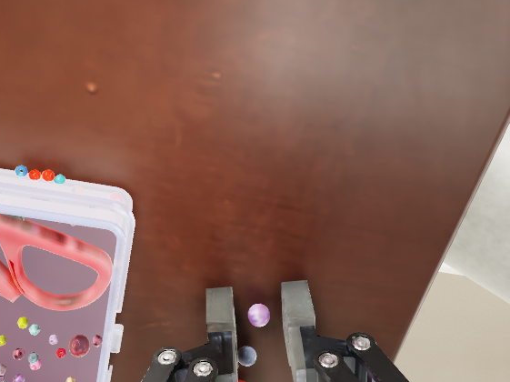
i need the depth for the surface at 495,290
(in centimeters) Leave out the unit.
48.5
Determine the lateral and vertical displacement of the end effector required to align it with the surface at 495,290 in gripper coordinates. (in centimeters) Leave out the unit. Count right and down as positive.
(22.3, 19.5)
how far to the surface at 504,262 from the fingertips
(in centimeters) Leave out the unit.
34.5
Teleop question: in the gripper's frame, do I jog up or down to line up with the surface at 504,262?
down
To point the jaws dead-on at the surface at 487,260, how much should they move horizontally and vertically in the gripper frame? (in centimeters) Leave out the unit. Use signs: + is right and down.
(20.8, 16.1)
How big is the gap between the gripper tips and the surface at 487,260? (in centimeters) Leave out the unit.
35.1
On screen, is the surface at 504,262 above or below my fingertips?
above
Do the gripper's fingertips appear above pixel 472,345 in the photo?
yes
